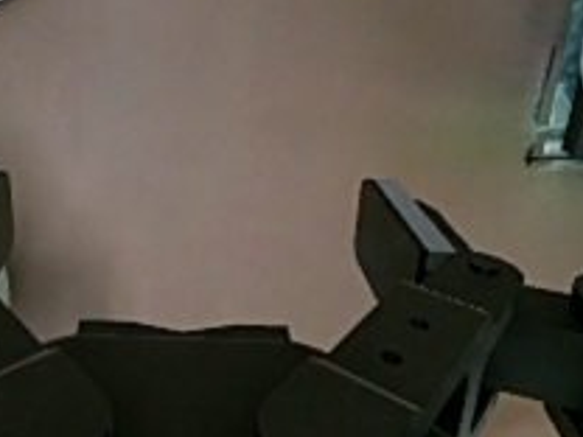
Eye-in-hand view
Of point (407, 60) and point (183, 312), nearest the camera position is point (407, 60).
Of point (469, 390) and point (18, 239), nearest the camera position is point (469, 390).
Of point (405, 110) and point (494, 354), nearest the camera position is point (494, 354).
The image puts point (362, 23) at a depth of 45.3 centimetres.
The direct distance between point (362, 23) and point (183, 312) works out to 28.5 centimetres.
